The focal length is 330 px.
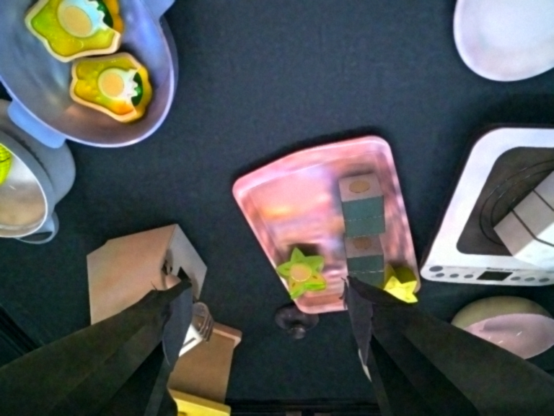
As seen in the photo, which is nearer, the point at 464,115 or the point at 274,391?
the point at 464,115

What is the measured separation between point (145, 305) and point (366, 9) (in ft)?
0.775

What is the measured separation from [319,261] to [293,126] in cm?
14.4

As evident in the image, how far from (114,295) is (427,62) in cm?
32.1

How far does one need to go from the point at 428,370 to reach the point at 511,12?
263 millimetres

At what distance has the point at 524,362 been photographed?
0.065 metres

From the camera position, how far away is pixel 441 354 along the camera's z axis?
6.9 cm

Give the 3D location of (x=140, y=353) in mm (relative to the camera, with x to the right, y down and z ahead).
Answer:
(-35, 38, 86)

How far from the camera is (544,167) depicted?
25.9 cm

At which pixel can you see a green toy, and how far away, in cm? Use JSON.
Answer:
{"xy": [303, 278], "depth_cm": 34.1}

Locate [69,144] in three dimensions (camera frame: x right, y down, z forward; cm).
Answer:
(-19.4, -5.9, 31.1)

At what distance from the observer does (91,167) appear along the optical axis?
0.325 m

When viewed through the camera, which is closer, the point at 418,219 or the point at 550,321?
the point at 418,219

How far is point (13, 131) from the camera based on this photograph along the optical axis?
26.1 centimetres

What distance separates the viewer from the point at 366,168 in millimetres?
306

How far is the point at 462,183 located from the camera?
0.893 feet

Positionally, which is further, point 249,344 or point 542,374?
point 249,344

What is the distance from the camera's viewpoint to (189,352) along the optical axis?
1.406ft
